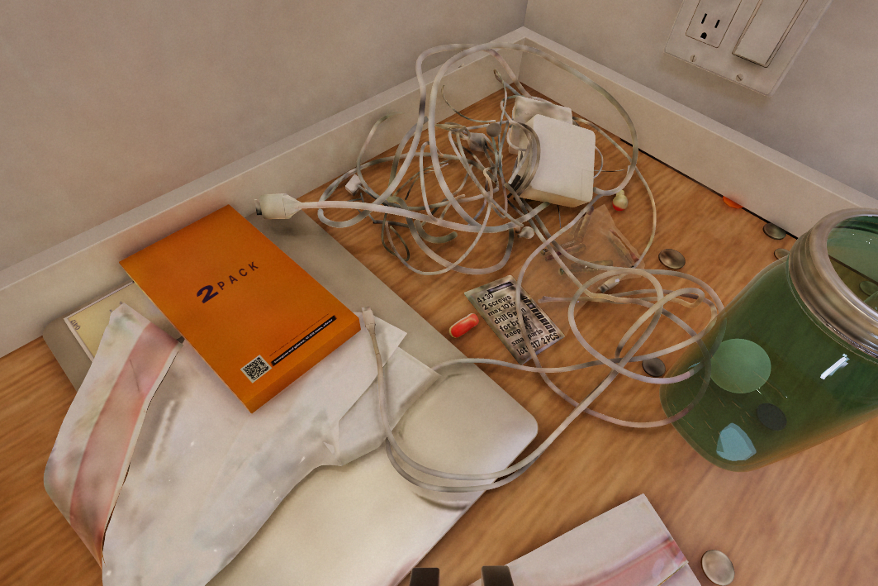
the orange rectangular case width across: 3.8 inches
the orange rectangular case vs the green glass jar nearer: the green glass jar
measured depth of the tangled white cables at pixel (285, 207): 15.1 inches
